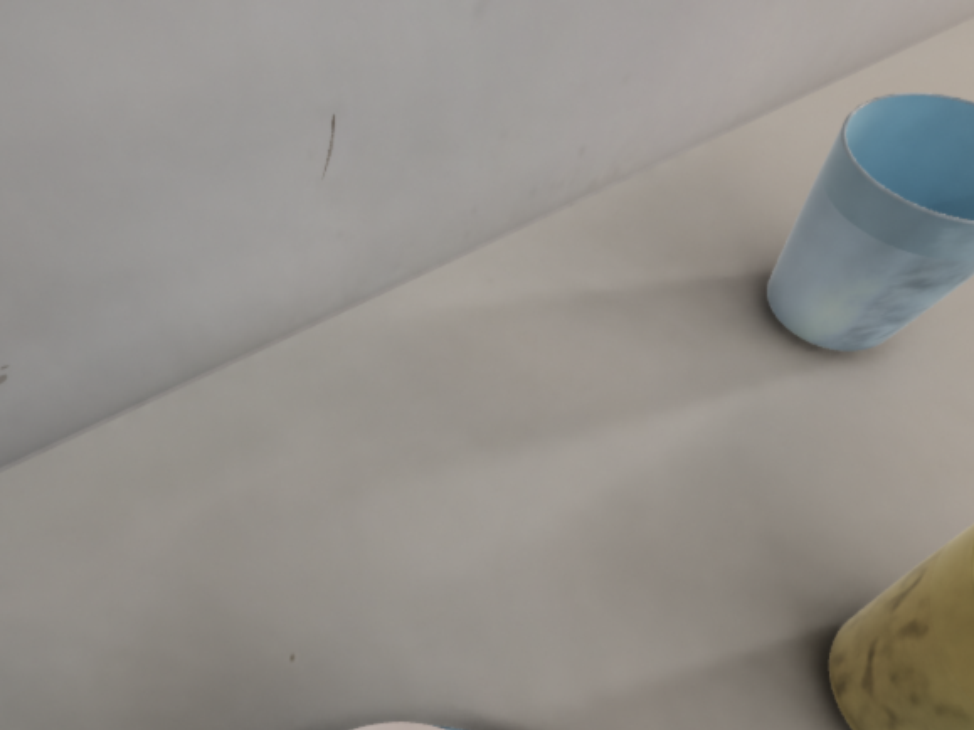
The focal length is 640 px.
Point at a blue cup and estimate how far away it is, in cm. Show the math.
Location: (966, 195)
Edge pixels: (838, 133), (958, 287)
Size in pixels = √((958 - 838)² + (287 - 133)²) = 195 px
Physical size ≈ 7.5 cm
Distance = focal length × physical size / size in pixels = 640 × 7.5 / 195 = 24.6 cm
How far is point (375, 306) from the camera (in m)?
0.308
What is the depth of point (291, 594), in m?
0.237
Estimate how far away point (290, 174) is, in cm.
23.5
